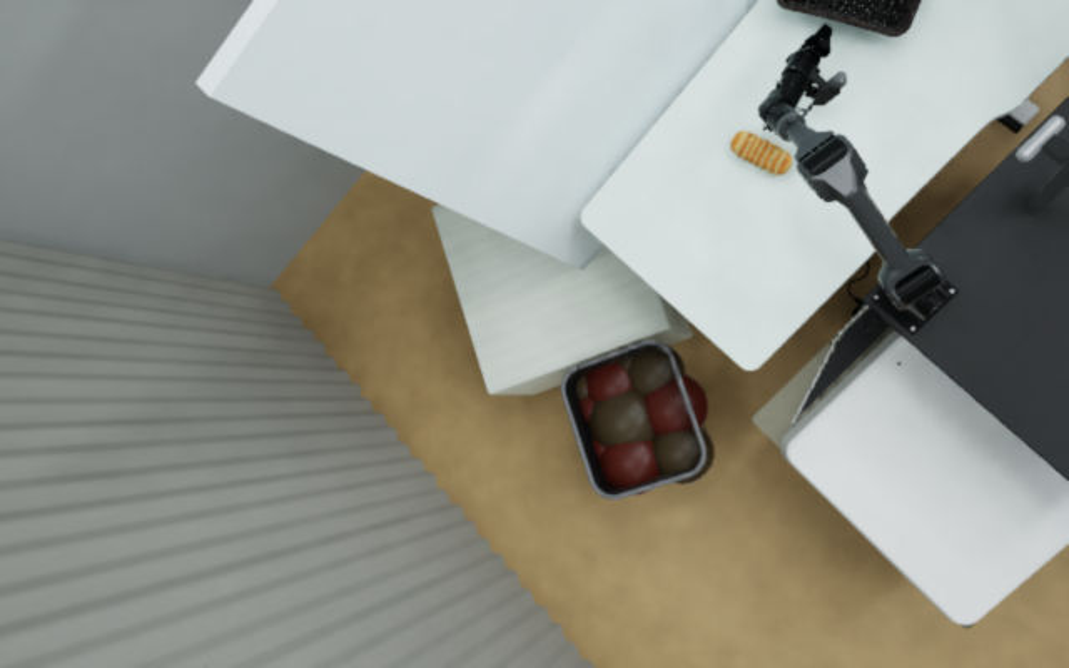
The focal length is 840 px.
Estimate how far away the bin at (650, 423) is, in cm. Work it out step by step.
True size ≈ 40.0 cm
Opposite edges: (618, 349), (663, 485)
Apparent size = √((663 - 618)² + (485 - 349)²) = 143 px
Depth = focal length × true size / apparent size = 840 × 40.0 / 143 = 235.0 cm
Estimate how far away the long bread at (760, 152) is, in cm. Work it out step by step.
True size ≈ 14.9 cm
Opposite edges: (731, 138), (789, 167)
Apparent size = √((789 - 731)² + (167 - 138)²) = 65 px
Depth = focal length × true size / apparent size = 840 × 14.9 / 65 = 192.6 cm
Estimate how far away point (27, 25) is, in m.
1.910
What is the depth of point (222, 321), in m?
2.749
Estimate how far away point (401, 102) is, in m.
1.304
